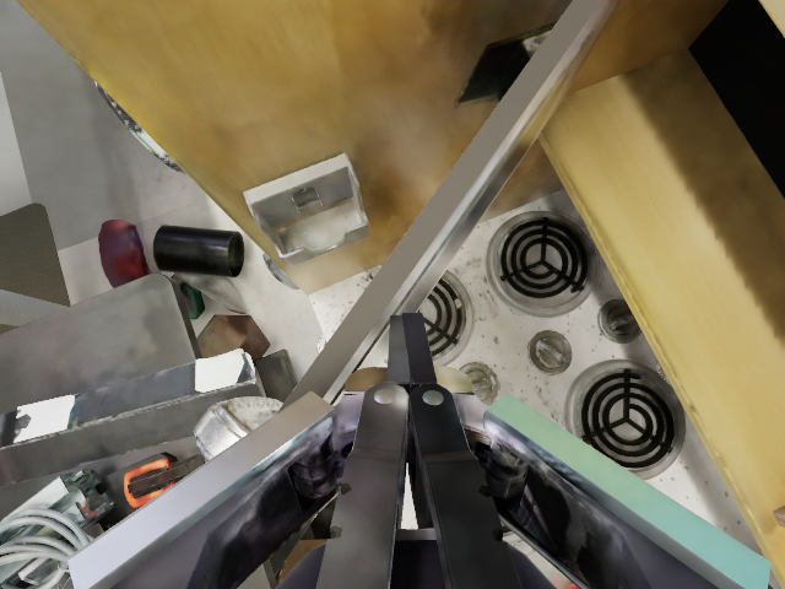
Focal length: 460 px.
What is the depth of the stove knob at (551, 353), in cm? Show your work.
Physical span ≈ 3.4 cm
Edges: (548, 338), (555, 368)
Apparent span = √((555 - 548)² + (368 - 338)²) = 31 px
Depth = focal length × physical span / apparent span = 460 × 3.4 / 31 = 50.5 cm
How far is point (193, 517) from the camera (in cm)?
8.8
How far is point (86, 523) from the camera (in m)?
0.361
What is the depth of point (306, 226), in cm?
35.7
